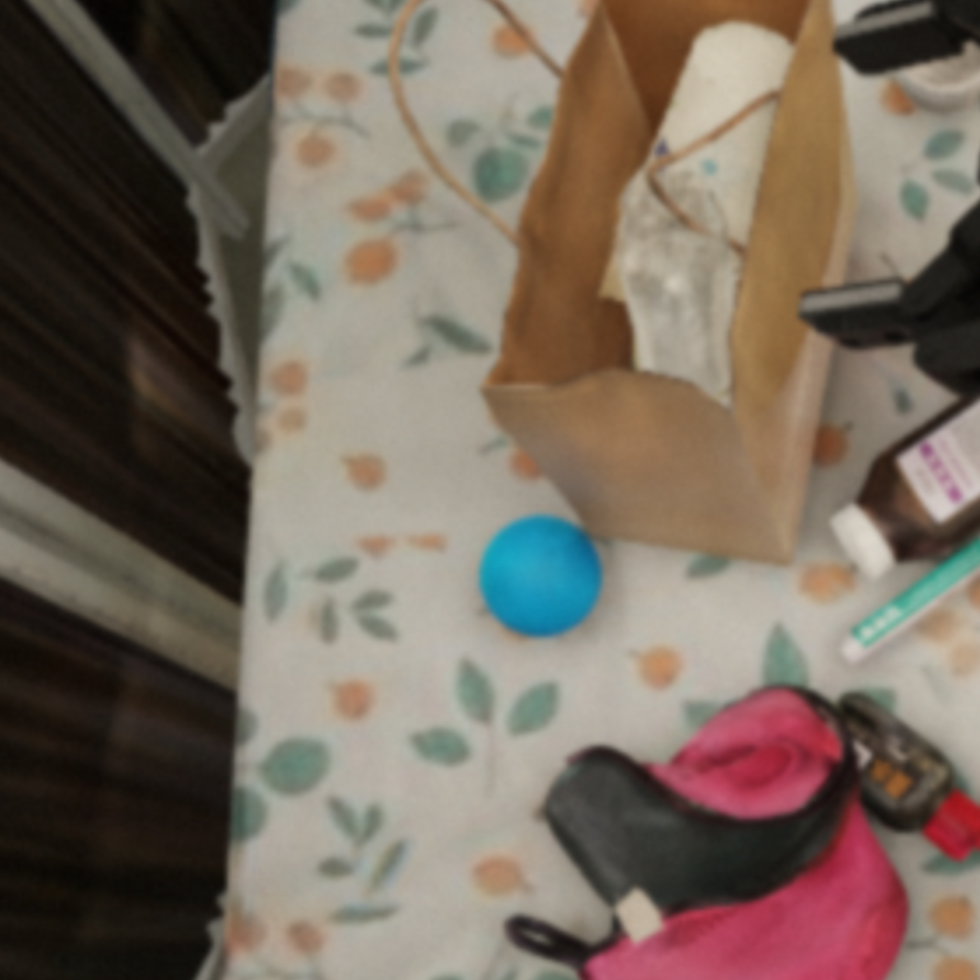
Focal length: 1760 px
[INFO] the blue ball est. width (centimeters): 6.1
